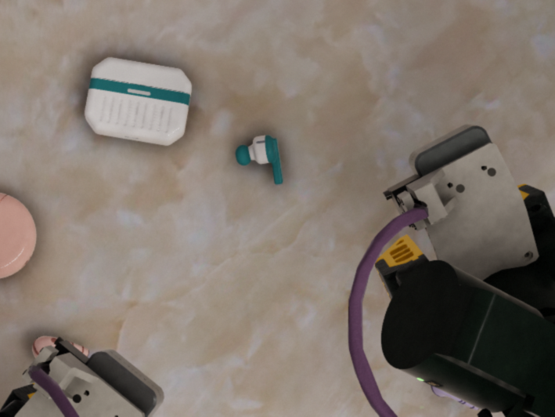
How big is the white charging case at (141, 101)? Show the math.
Real span ≈ 6.0 cm
Opposite edges: (88, 93), (188, 109)
Apparent span = √((188 - 88)² + (109 - 93)²) = 101 px
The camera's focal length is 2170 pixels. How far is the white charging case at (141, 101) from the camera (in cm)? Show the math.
Depth = focal length · real span / apparent span = 2170 · 6.0 / 101 = 128.9 cm
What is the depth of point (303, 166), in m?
1.305
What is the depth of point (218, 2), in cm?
132.5
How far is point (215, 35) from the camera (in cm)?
132.1
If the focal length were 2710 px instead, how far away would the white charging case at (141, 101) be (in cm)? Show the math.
Depth = focal length · real span / apparent span = 2710 · 6.0 / 101 = 161.0 cm
